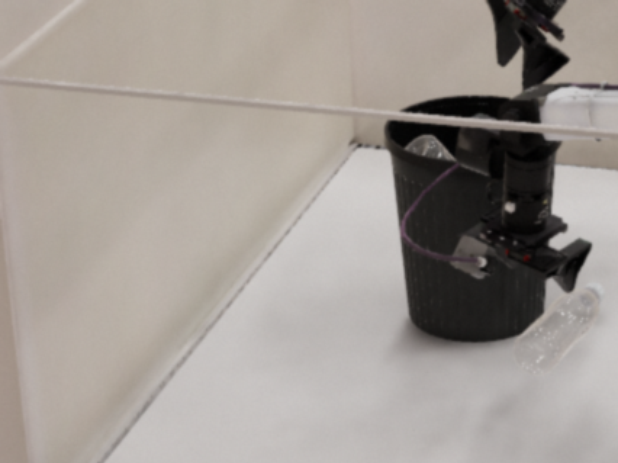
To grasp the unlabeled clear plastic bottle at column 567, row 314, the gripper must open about 0.06 m.
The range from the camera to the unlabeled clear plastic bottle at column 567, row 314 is 3.65 m.
